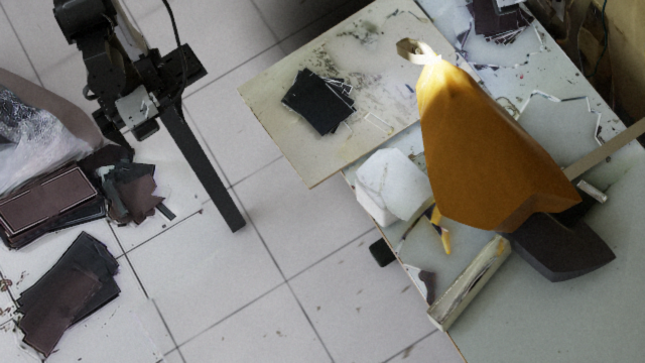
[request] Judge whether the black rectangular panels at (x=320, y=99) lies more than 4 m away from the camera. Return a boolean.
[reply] false
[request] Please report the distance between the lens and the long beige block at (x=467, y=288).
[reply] 1.98 m
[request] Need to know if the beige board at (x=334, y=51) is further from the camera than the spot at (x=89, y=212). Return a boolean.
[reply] false
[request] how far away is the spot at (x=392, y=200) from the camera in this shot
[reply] 2.02 m
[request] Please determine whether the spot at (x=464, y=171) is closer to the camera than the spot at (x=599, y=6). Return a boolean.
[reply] true
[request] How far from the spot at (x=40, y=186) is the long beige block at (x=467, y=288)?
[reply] 1.45 m
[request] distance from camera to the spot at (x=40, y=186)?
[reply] 3.04 m
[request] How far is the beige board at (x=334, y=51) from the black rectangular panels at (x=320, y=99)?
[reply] 0.11 m
